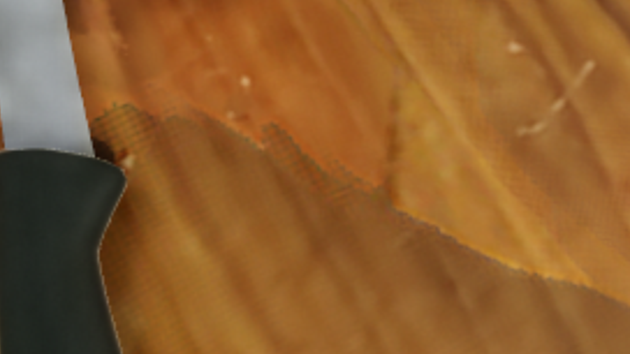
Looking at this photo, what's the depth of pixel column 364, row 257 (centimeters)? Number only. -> 20.8
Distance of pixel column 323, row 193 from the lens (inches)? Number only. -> 8.4
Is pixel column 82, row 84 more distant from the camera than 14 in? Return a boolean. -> False
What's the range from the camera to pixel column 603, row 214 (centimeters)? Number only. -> 21.4
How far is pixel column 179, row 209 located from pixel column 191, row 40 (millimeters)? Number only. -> 45
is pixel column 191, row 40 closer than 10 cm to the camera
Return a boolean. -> False
